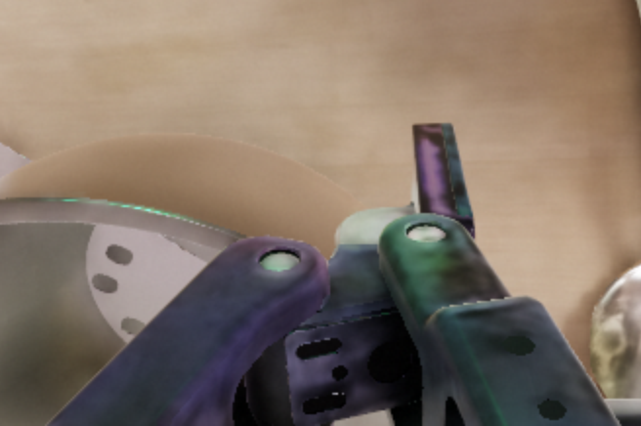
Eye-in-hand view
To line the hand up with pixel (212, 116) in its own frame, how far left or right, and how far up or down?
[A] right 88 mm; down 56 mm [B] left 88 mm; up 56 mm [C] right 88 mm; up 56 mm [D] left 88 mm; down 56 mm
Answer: D
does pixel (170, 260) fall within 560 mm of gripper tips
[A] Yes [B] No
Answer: A
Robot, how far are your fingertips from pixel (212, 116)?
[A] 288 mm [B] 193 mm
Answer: B
